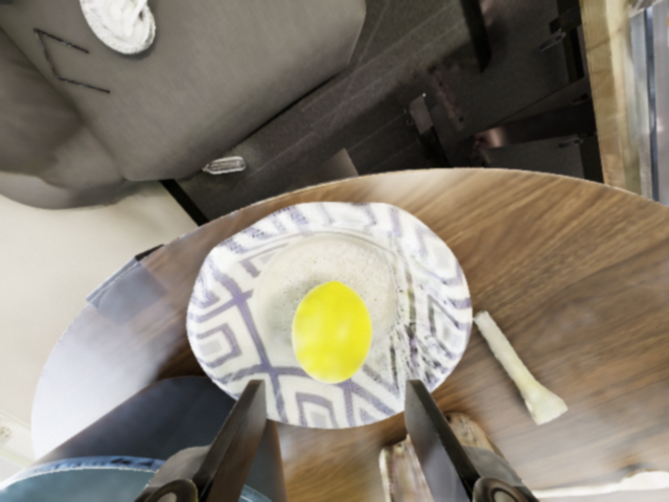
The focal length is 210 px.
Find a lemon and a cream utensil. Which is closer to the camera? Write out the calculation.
Lemon: pixel (338, 311), depth ≈ 10.1 cm
Cream utensil: pixel (535, 396), depth ≈ 17.0 cm
Depths: 10.1 < 17.0
Closer to the camera: lemon
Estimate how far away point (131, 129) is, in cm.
66.1
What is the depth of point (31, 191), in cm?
59.1
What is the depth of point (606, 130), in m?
0.346
